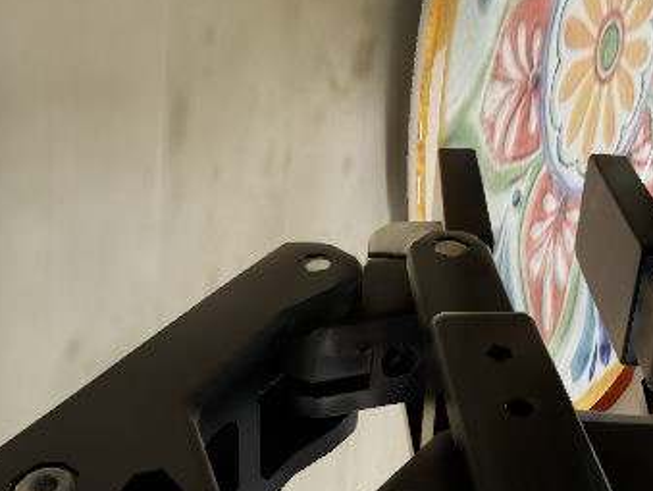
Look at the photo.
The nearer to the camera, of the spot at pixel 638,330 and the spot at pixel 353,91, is the spot at pixel 638,330.
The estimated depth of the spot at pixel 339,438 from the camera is 5 inches.
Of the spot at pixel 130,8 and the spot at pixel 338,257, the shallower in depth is the spot at pixel 338,257.
